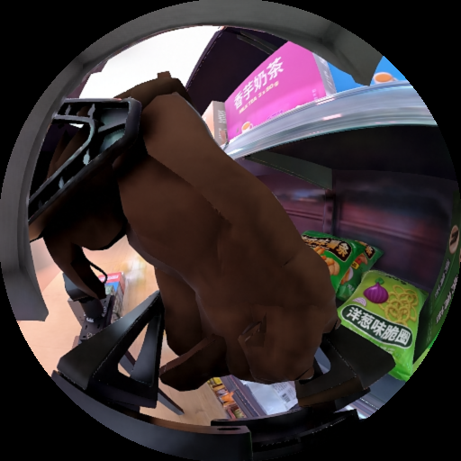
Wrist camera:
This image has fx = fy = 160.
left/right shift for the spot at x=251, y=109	Right by 4.7 cm
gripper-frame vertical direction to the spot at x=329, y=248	Down
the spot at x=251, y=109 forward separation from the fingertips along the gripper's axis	21.5 cm
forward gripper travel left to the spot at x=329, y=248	14.0 cm
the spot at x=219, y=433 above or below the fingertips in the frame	Below
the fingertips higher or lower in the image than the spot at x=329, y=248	Lower
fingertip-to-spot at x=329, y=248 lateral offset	Right by 19.0 cm
